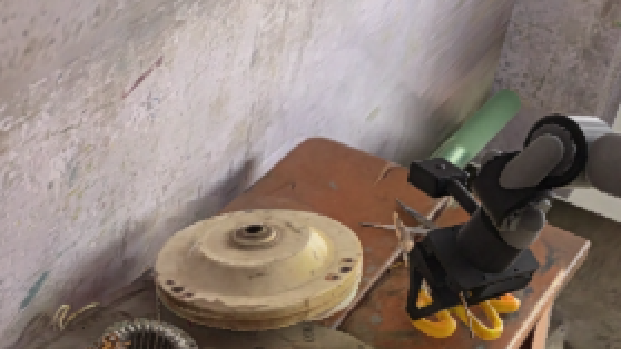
[INFO] measured depth of the cream fan motor casing at pixel (205, 261): 5 feet
[INFO] deeper of the spot at (493, 161) and the spot at (401, 234): The spot at (401, 234)
[INFO] the spot at (245, 230) depth from viewpoint: 5 feet
[INFO] camera range to the spot at (330, 245): 5 feet
[INFO] camera depth of the spot at (168, 347): 5 feet
[INFO] estimated depth of the spot at (259, 327): 5 feet
[INFO] the spot at (168, 347) to the spot at (401, 234) dist: 1 foot
